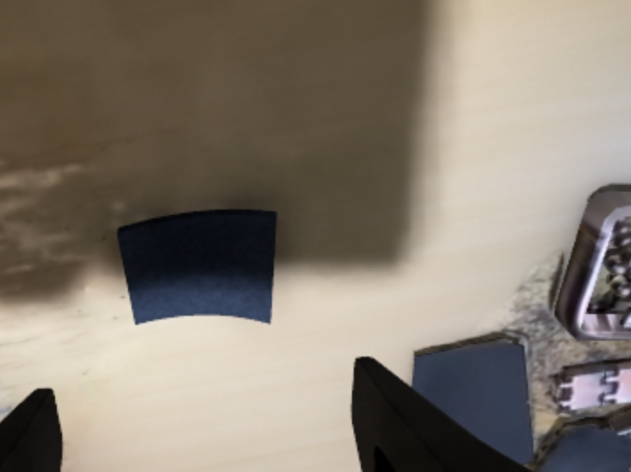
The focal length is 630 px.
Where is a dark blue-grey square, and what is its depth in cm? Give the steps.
Location: (233, 256)
Edges: (122, 267), (273, 267)
Size in pixels = 273 - 122 = 151 px
Real size ~ 3.5 cm
Distance from the camera = focal length * real size / size in pixels = 630 * 3.5 / 151 = 14.6 cm
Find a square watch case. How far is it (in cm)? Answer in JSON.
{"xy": [603, 208], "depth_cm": 14.8}
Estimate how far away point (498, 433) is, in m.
0.18
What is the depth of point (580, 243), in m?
0.15
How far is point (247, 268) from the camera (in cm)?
14.9
